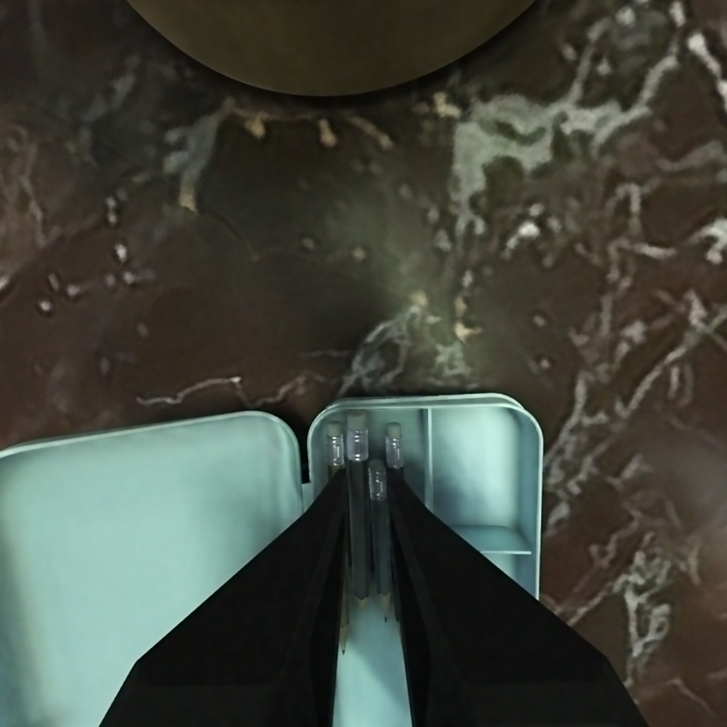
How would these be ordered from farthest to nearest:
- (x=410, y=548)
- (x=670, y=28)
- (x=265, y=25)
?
1. (x=670, y=28)
2. (x=265, y=25)
3. (x=410, y=548)

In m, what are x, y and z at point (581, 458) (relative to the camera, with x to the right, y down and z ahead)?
(0.094, 0.041, 0.124)

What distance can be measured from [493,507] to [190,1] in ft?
0.66

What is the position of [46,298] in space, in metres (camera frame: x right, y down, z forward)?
(-0.150, -0.031, 0.136)

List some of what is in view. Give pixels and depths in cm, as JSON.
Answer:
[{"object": "green pencil", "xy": [397, 459], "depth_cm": 12.1}, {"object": "teal pencil", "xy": [379, 548], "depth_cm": 12.7}, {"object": "yellow writing utensil", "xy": [332, 425], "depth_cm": 12.2}, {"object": "black pencil", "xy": [360, 512], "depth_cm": 11.4}]

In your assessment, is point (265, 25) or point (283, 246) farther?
point (283, 246)

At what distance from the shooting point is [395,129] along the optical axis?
0.11m

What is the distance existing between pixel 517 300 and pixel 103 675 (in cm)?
20.3

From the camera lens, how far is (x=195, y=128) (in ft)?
0.40

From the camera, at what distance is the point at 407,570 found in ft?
0.28

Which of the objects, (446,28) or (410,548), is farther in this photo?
(446,28)

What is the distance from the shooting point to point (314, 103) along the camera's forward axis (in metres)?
0.12

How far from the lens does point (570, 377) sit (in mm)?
120

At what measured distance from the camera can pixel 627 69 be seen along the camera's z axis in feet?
0.35

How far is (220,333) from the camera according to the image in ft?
0.43

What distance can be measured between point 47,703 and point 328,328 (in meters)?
0.15

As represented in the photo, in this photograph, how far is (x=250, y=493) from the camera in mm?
111

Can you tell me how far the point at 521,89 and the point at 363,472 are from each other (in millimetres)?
157
